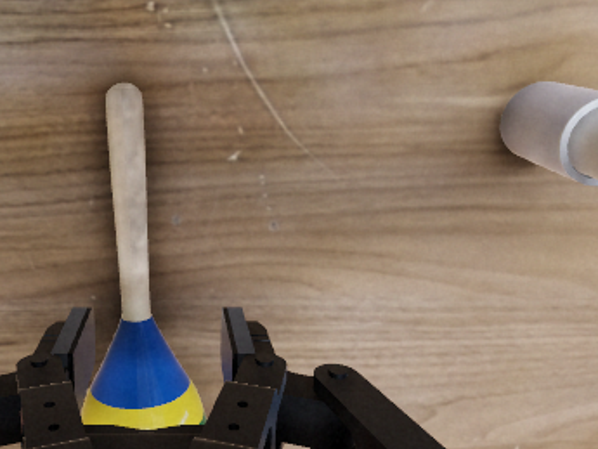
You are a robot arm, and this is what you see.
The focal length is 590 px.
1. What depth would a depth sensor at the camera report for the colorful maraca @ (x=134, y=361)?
24.8 cm
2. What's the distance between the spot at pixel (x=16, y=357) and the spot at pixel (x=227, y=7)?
19.5 cm
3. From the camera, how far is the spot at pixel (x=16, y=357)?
27.8 cm
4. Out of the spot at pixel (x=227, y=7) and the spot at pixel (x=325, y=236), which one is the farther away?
the spot at pixel (x=325, y=236)
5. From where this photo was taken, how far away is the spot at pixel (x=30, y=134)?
24.2 cm
